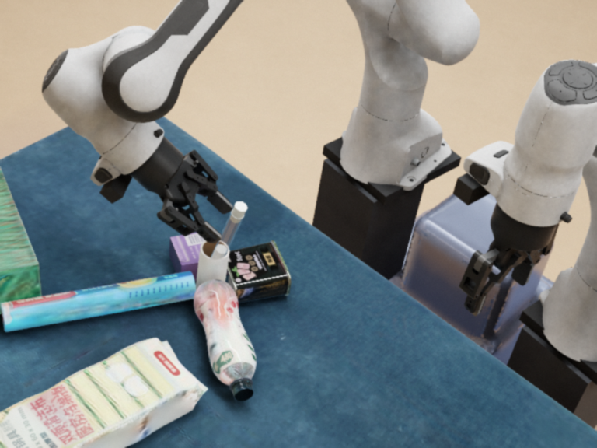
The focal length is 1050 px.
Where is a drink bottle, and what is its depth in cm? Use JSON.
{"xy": [229, 329], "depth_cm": 157.3}
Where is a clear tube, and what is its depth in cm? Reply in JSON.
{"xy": [228, 231], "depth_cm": 158.7}
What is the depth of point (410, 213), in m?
2.04
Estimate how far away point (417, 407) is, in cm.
159.1
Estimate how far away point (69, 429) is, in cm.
140.8
